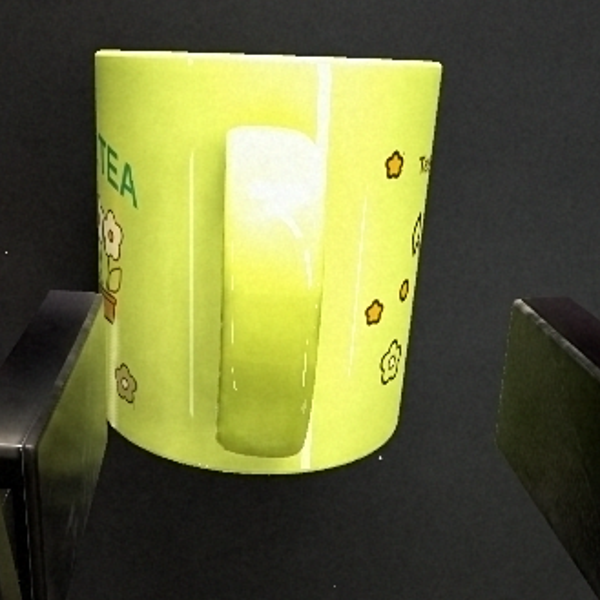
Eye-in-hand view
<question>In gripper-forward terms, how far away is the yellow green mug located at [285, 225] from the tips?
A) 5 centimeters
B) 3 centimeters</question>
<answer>B</answer>
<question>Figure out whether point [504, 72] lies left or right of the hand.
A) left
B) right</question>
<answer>B</answer>
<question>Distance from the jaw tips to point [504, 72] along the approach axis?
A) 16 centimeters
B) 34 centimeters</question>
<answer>A</answer>
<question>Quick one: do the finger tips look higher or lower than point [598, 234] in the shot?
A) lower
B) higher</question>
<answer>A</answer>
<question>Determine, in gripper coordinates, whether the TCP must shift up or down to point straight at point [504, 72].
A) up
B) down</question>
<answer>A</answer>
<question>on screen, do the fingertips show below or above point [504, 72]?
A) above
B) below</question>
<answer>B</answer>
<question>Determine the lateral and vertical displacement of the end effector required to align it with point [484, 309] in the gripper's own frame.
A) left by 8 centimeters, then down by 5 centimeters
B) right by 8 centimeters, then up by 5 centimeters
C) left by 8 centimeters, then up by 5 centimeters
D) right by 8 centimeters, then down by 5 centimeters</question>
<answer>D</answer>
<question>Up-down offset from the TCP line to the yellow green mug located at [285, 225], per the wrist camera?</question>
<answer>up by 1 centimeter</answer>
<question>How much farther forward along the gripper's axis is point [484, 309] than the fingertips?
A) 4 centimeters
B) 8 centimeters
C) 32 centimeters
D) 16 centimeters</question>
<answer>D</answer>
